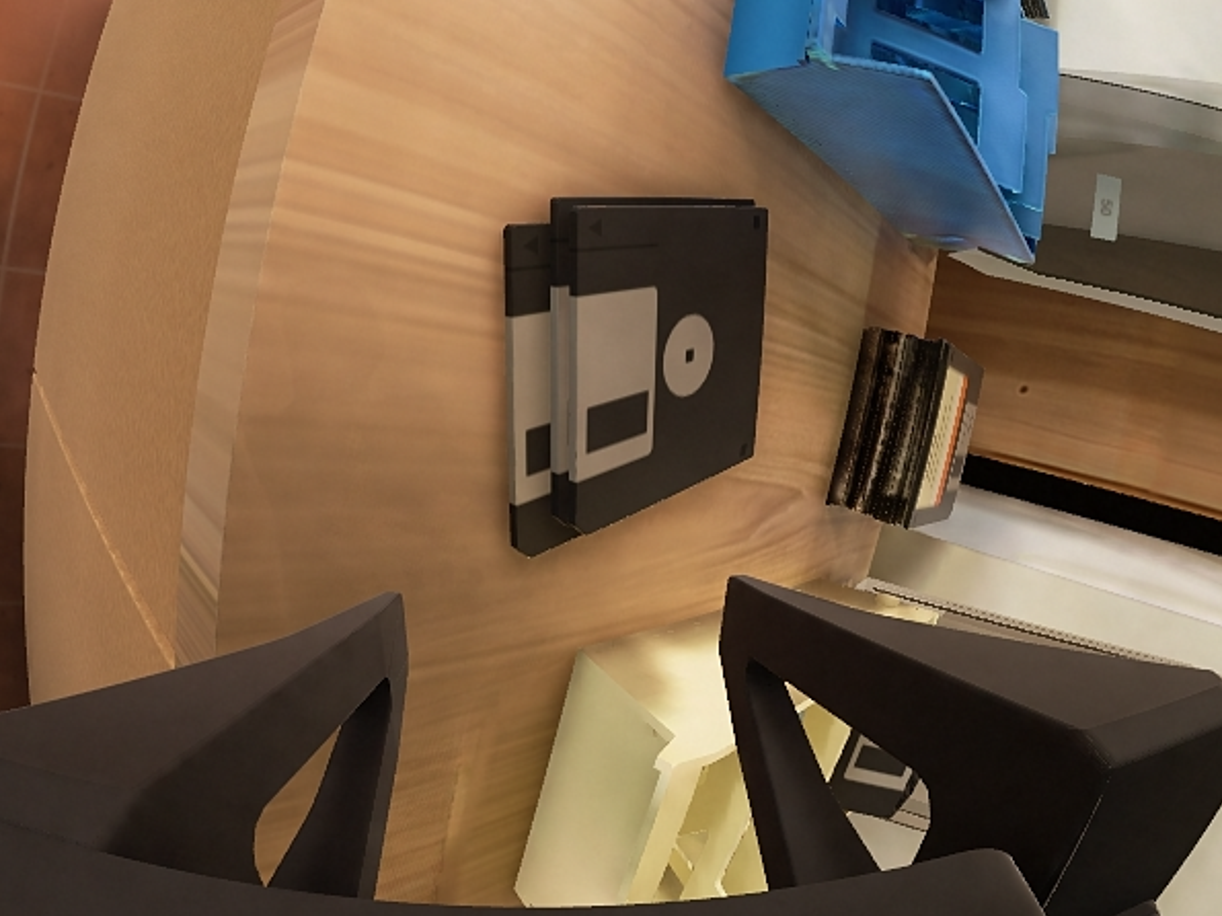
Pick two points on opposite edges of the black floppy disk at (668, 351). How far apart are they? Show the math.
Real size ≈ 9.2 cm
Opposite edges: (668, 205), (668, 496)
Apparent size = 496 - 205 = 291 px
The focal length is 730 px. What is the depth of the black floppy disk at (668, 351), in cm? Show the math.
Distance from the camera = focal length * real size / apparent size = 730 * 9.2 / 291 = 23.1 cm
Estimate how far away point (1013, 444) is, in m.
0.654
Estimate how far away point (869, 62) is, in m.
0.186
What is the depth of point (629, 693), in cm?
20.5
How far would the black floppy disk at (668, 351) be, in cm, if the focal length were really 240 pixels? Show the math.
Distance from the camera = focal length * real size / apparent size = 240 * 9.2 / 291 = 7.6 cm
